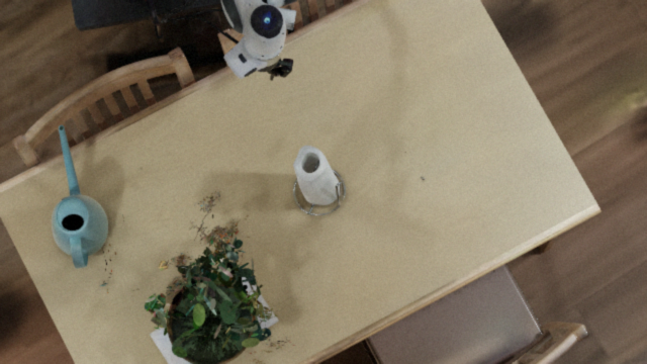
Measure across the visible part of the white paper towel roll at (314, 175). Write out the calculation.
Real size ~ 8.4 cm
Edges: (299, 184), (330, 167)
Apparent size = sqrt((330 - 299)**2 + (184 - 167)**2) = 35 px
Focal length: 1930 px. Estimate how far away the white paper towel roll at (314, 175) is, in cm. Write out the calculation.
Depth = focal length * real size / apparent size = 1930 * 8.4 / 35 = 463.2 cm
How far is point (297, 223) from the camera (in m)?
4.708
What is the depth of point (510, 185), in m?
4.721
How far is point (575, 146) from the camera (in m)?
5.491
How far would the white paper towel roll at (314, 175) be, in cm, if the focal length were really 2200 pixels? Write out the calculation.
Depth = focal length * real size / apparent size = 2200 * 8.4 / 35 = 528.0 cm
